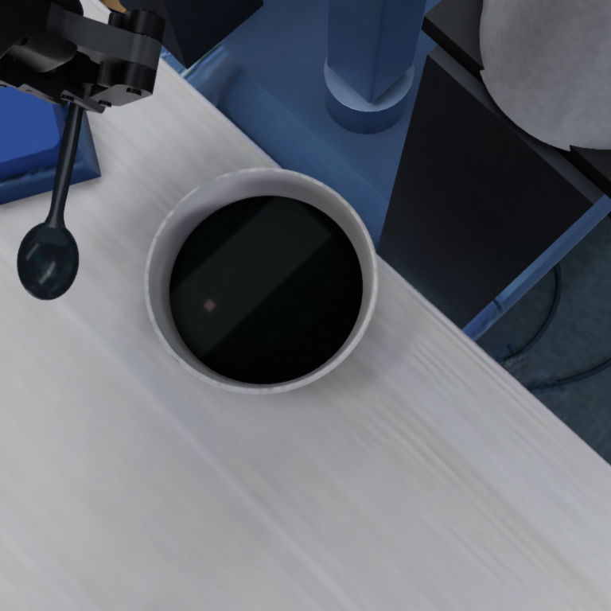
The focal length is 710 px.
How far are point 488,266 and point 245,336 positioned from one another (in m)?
0.324

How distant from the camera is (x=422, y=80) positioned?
0.482m

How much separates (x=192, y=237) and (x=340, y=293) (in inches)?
3.40

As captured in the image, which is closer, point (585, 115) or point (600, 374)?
point (585, 115)

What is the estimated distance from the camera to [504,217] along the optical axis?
1.759 ft

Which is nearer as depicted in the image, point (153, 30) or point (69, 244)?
point (153, 30)

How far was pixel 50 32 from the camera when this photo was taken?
0.211 metres

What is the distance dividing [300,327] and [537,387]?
802 mm

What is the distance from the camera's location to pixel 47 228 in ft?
1.080

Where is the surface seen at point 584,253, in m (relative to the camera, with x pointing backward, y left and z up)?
(-1.142, -0.446, 0.083)

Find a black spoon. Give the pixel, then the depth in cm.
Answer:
[36, 261], 33.4 cm

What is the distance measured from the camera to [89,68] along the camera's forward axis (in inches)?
10.77

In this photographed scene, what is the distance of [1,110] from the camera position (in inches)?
15.91

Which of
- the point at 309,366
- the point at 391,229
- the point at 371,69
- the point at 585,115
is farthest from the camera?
the point at 371,69

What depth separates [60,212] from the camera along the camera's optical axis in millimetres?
326

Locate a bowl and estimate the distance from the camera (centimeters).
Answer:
[240,311], 38.1 centimeters

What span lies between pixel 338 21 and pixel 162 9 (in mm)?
211

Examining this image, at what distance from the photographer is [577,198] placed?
0.438 metres

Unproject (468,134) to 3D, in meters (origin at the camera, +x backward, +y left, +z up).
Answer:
(-0.487, -0.112, 0.116)
